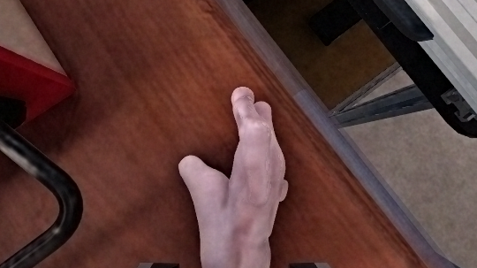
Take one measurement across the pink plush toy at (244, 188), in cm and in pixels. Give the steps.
Physical size ≈ 4.1 cm
Endpoints: (192, 200), (285, 180)
Size in pixels = √((285 - 192)² + (200 - 180)²) = 95 px
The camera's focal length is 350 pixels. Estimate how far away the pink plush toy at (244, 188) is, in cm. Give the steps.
Distance from the camera = focal length × physical size / size in pixels = 350 × 4.1 / 95 = 15.1 cm
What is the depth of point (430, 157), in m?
0.823
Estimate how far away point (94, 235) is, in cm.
16.4
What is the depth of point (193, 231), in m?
0.165
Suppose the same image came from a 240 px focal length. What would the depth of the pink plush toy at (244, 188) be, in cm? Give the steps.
Distance from the camera = focal length × physical size / size in pixels = 240 × 4.1 / 95 = 10.4 cm
